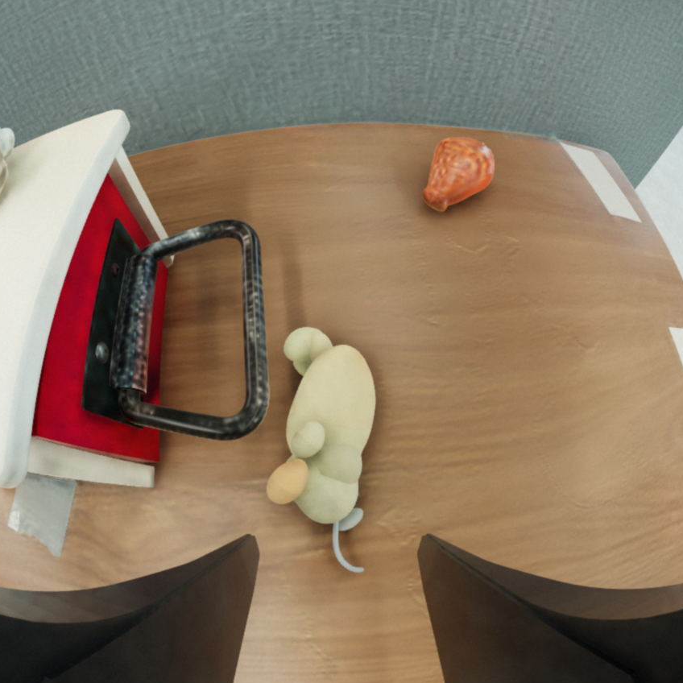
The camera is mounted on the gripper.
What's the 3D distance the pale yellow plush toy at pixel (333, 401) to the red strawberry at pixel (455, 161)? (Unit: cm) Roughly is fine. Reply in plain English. Estimated: 16 cm.
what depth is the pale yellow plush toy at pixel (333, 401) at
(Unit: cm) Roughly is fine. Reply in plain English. Close to 14 cm.
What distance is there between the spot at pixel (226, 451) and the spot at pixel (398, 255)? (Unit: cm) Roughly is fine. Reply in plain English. About 14 cm, straight-line.
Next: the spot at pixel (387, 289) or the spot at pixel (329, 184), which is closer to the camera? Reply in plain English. That would be the spot at pixel (387, 289).
